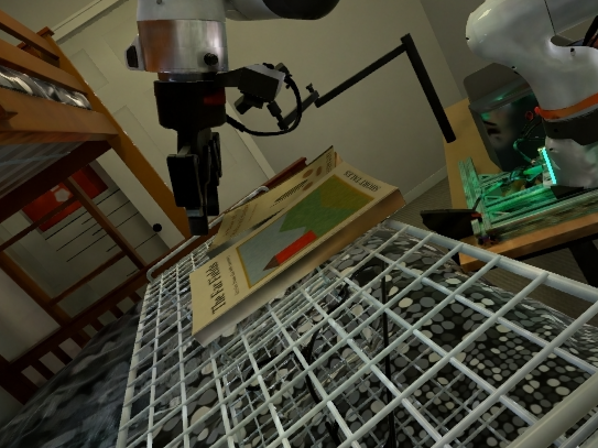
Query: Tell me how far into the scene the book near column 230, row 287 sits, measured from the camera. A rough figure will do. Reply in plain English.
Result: The z-distance from the camera to the book near column 230, row 287 is 32 centimetres.
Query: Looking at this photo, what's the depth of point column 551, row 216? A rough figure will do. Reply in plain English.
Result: Point column 551, row 216 lies at roughly 80 centimetres from the camera.
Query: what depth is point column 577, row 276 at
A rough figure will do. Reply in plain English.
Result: The estimated depth of point column 577, row 276 from the camera is 156 centimetres.
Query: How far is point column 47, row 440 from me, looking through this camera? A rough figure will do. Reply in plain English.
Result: The depth of point column 47, row 440 is 117 centimetres.
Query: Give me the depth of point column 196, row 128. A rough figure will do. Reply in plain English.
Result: Point column 196, row 128 has a depth from the camera of 42 centimetres.
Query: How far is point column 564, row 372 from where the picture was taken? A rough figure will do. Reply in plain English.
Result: Looking through the camera, point column 564, row 372 is about 51 centimetres away.
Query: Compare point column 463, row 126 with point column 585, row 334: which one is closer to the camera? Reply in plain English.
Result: Depth-wise, of point column 463, row 126 and point column 585, row 334, the nearer is point column 585, row 334.
